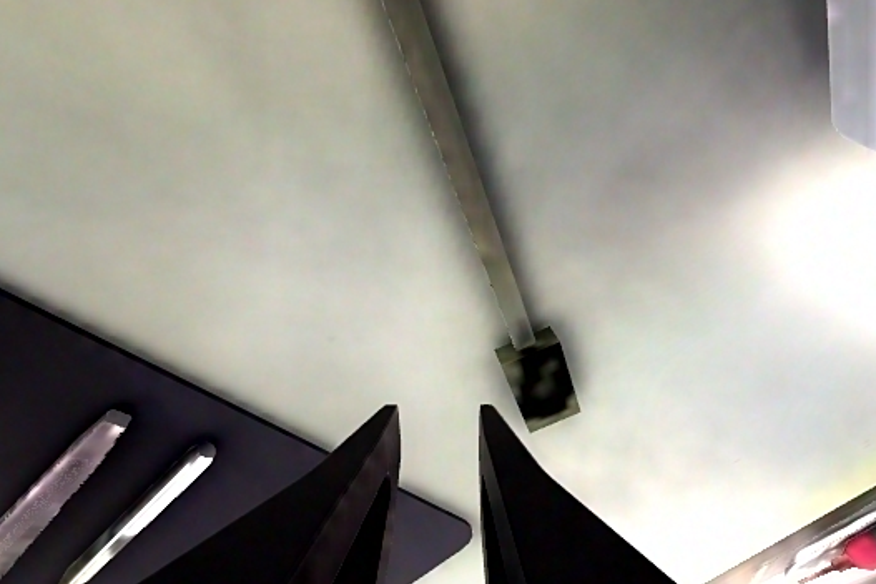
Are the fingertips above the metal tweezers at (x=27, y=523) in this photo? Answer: Yes.
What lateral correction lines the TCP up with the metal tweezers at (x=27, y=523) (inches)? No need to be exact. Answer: Left by 5 in.
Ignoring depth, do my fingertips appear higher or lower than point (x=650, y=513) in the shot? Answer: Higher.
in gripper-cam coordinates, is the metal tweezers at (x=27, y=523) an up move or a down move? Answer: Down.
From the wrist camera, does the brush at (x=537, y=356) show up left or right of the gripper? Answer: Right.
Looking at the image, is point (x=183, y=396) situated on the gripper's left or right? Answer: Left.
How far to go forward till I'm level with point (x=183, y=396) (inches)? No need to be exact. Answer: ~1 in.
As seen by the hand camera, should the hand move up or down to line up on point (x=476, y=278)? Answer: Up.
